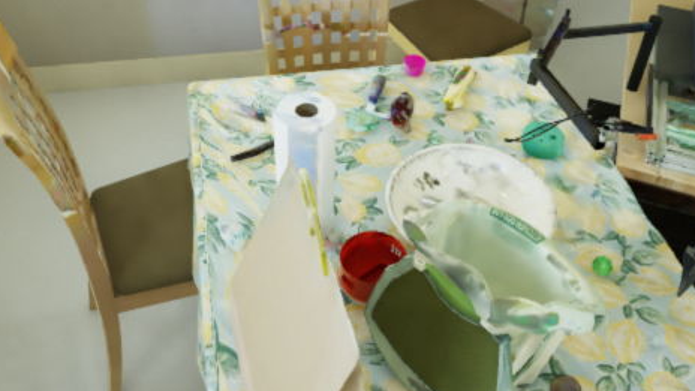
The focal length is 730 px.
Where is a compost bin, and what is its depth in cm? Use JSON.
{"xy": [439, 312], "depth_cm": 107.8}
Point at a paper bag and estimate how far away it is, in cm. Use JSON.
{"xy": [283, 285], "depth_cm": 100.4}
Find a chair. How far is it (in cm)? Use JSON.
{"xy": [128, 216], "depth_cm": 179.7}
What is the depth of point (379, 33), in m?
2.132
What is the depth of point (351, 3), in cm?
208.4
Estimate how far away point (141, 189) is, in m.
1.870
